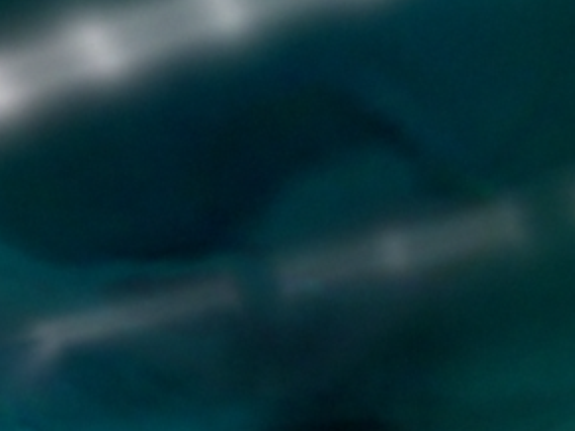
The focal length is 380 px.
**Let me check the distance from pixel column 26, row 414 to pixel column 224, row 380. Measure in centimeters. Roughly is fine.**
About 5 cm apart.

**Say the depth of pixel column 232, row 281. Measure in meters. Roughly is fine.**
Close to 0.07 m.

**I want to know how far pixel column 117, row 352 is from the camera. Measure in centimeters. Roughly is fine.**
The camera is 8 cm from pixel column 117, row 352.

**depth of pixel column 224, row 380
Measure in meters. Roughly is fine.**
I'd say 0.08 m.

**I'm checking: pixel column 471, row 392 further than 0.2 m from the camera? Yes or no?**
no

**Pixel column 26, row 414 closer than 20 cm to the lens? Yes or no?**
yes

